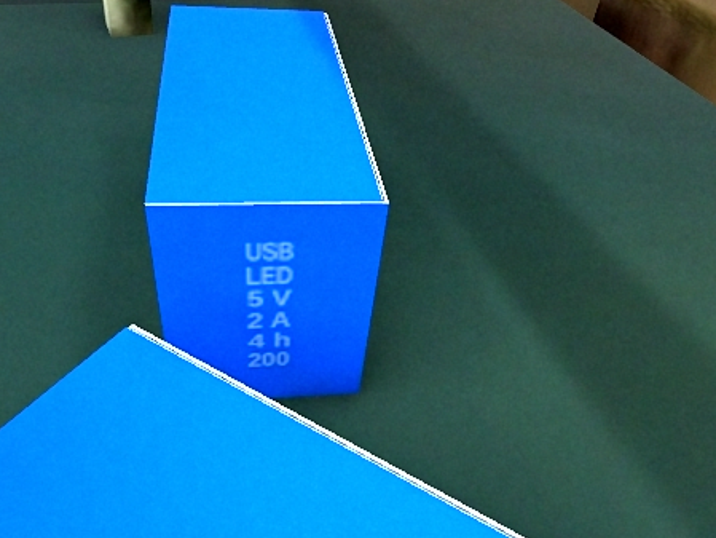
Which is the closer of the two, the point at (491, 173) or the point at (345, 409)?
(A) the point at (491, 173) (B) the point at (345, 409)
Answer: B
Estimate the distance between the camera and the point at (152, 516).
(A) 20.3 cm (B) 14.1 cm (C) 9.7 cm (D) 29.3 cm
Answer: B
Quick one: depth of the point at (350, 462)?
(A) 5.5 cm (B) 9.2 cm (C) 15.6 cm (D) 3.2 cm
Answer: C
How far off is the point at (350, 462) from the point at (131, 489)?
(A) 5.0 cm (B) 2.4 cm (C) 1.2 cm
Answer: A
